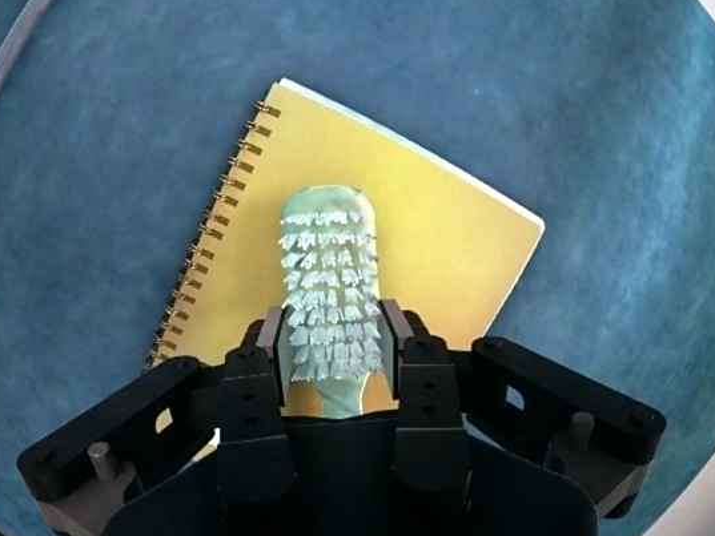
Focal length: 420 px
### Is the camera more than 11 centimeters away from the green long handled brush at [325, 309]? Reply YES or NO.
YES.

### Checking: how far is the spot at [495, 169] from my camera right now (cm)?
19.8 centimeters.

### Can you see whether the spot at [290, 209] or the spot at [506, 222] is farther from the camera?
The spot at [506, 222].

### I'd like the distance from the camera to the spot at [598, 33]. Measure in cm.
18.1 centimeters.

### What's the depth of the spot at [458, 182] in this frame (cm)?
19.0 centimeters.

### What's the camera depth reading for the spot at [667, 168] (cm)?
20.9 centimeters.

